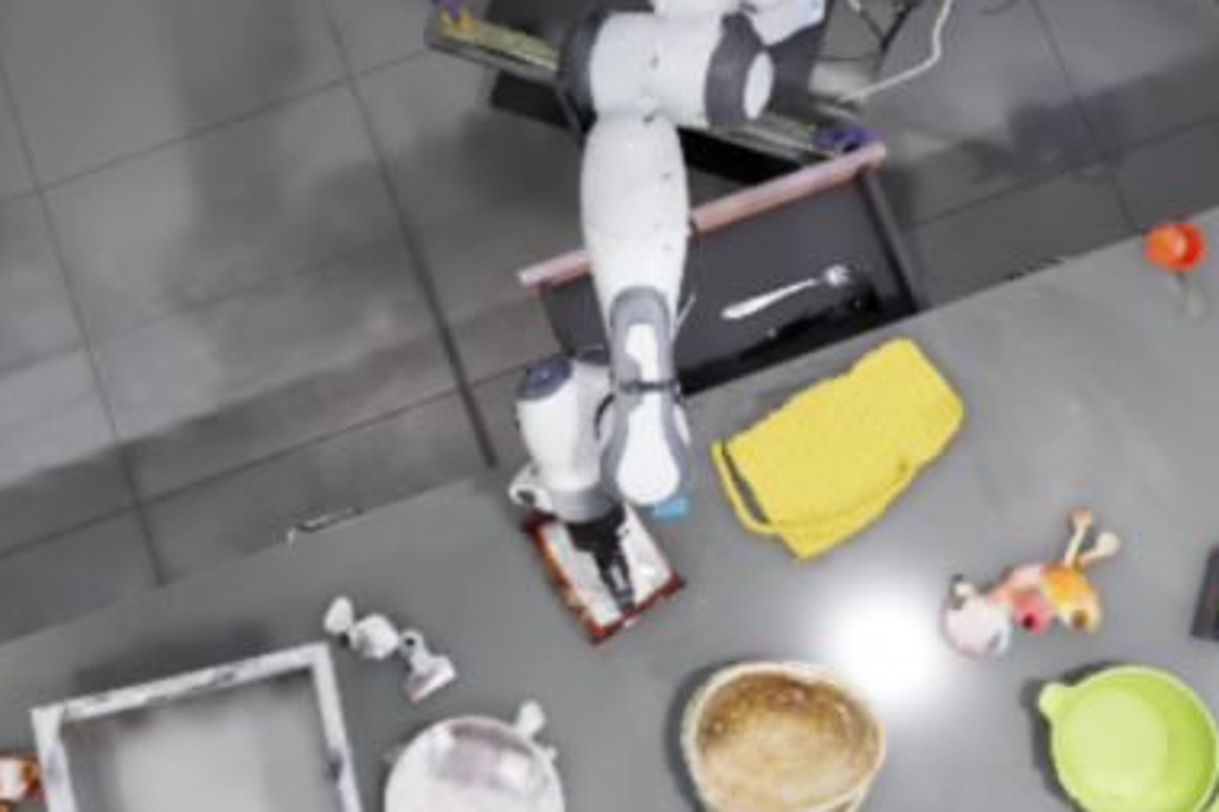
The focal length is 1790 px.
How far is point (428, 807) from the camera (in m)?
2.160
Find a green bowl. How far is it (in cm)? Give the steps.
Location: (1124, 749)
Opposite edges: (1059, 774), (1215, 735)
Span in pixels = √((1215 − 1059)² + (774 − 735)²) = 161 px
Physical span ≈ 18.3 cm
Distance from the camera = focal length × physical span / span in pixels = 1790 × 18.3 / 161 = 203.5 cm
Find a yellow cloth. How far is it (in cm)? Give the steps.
Location: (874, 406)
Opposite edges: (738, 515), (950, 388)
Span in pixels = √((950 − 738)² + (515 − 388)²) = 247 px
Physical span ≈ 30.4 cm
Distance from the camera = focal length × physical span / span in pixels = 1790 × 30.4 / 247 = 220.3 cm
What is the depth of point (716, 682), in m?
2.091
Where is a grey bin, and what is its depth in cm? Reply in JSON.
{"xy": [184, 755], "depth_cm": 218.8}
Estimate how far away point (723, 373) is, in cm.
237.0
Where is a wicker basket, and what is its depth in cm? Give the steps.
Location: (813, 762)
Opposite edges: (686, 742), (884, 742)
Span in pixels = 884 − 686 = 198 px
Physical span ≈ 23.1 cm
Distance from the camera = focal length × physical span / span in pixels = 1790 × 23.1 / 198 = 208.8 cm
